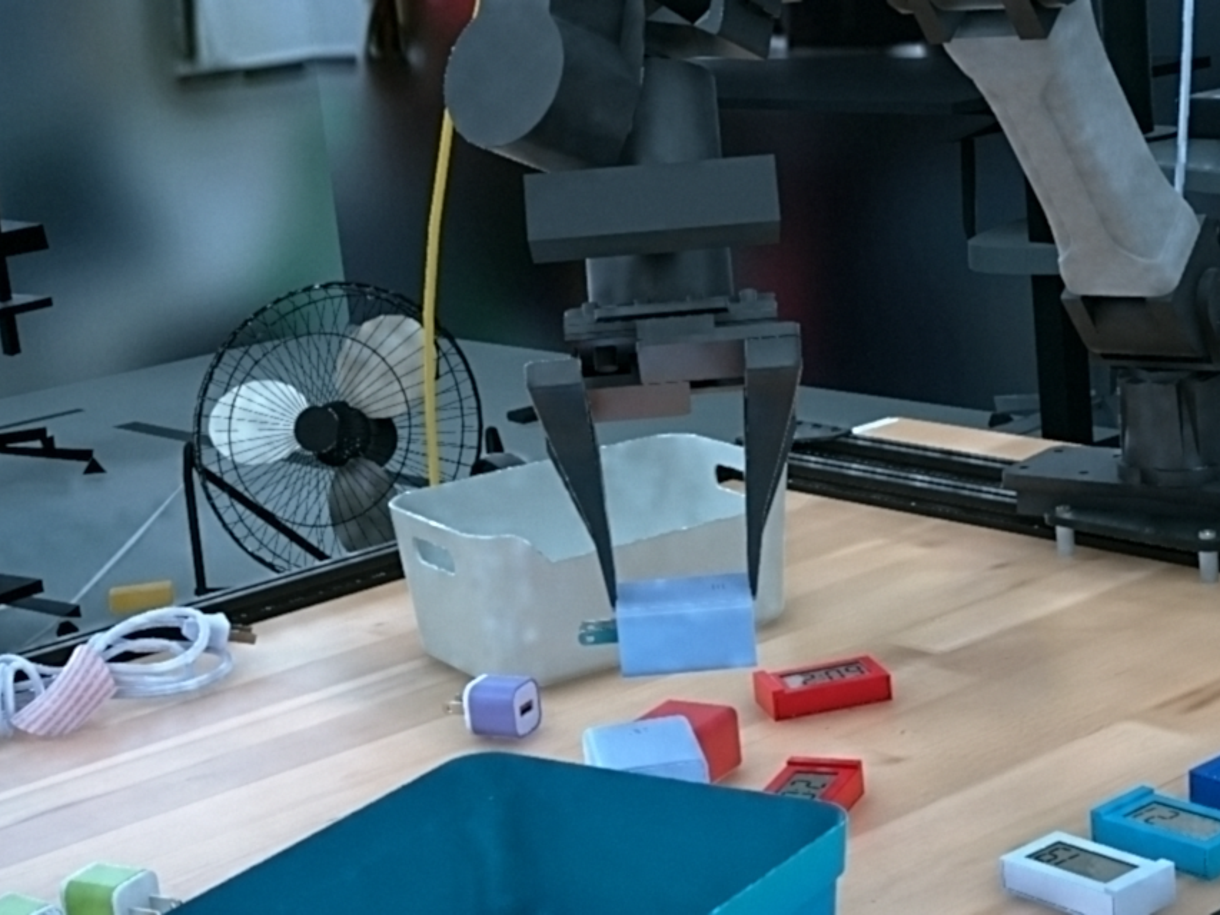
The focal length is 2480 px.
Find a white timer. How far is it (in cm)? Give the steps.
Position in the image: (1134, 887)
Opposite edges: (1002, 856), (1173, 901)
Span in the image = sqrt((1173 - 1002)^2 + (901 - 856)^2) = 177 px
Actual span: about 6.9 cm
Distance = focal length * actual span / span in the image = 2480 * 6.9 / 177 = 96.7 cm
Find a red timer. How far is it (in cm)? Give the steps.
Position in the image: (791, 704)
Opposite edges: (755, 698), (890, 678)
Span in the image = sqrt((890 - 755)^2 + (698 - 678)^2) = 136 px
Actual span: about 6.7 cm
Distance = focal length * actual span / span in the image = 2480 * 6.7 / 136 = 122.2 cm
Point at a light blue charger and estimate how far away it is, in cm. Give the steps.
Position in the image: (688, 635)
Opposite edges: (579, 634), (753, 619)
Span in the image = sqrt((753 - 579)^2 + (634 - 619)^2) = 175 px
Actual span: about 7.1 cm
Distance = focal length * actual span / span in the image = 2480 * 7.1 / 175 = 100.6 cm
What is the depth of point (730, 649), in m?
0.973
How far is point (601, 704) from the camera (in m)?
1.244
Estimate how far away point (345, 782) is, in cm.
116.8
